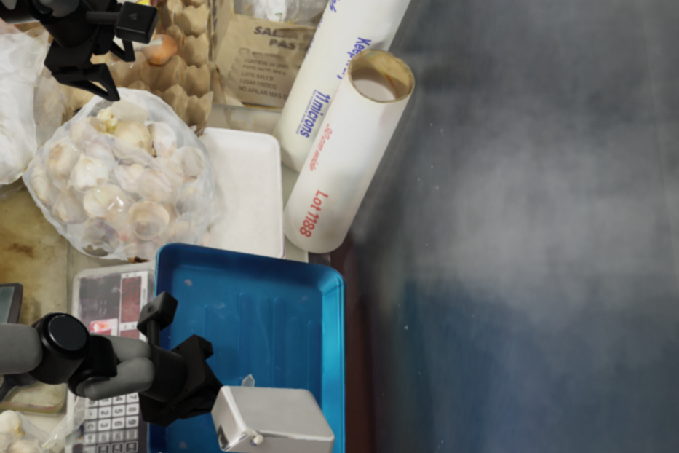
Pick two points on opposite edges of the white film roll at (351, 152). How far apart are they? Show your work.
Actual size ≈ 8.4 cm
Opposite edges: (316, 136), (378, 165)
Apparent size = √((378 − 316)² + (165 − 136)²) = 68 px
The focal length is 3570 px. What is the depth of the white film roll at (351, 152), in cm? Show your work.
Depth = focal length × actual size / apparent size = 3570 × 8.4 / 68 = 441.0 cm
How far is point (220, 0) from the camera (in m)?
4.530
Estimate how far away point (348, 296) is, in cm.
449.7
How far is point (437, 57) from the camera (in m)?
4.213
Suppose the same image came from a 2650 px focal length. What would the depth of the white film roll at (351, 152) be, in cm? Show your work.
Depth = focal length × actual size / apparent size = 2650 × 8.4 / 68 = 327.4 cm
